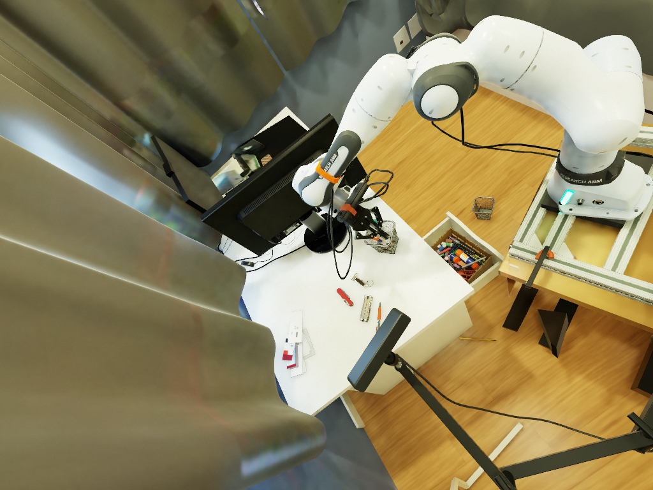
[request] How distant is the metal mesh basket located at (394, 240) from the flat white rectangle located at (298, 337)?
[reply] 20.2 in
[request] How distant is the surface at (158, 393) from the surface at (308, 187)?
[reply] 23.0 in
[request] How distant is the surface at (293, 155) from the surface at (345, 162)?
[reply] 12.5 in
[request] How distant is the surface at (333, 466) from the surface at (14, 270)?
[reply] 45.3 in
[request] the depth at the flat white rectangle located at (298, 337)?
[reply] 47.8 in
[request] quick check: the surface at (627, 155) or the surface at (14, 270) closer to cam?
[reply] The surface at (14, 270)
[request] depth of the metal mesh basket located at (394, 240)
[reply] 45.5 in
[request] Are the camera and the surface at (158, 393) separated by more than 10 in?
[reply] Yes
